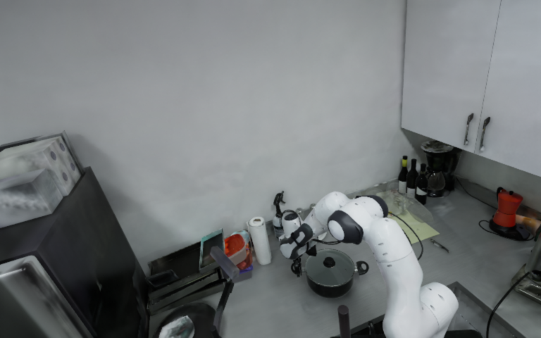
How much distance separates the camera from the black coffee maker seen at column 446, row 166 (meters)? Tell me briefly. Answer: Somewhere near 1.88 m.
i need the depth for the dotted carton seen at column 39, row 154
Answer in meters. Tell me briefly. Answer: About 1.02 m from the camera.
Would the point at column 60, row 243 be farther from the viewpoint than the black pot seen at column 339, row 290? Answer: no
Where along the depth axis is the cabinet door seen at column 454, row 115, counting from the camera (meters)? Tell me briefly. Answer: About 1.48 m.
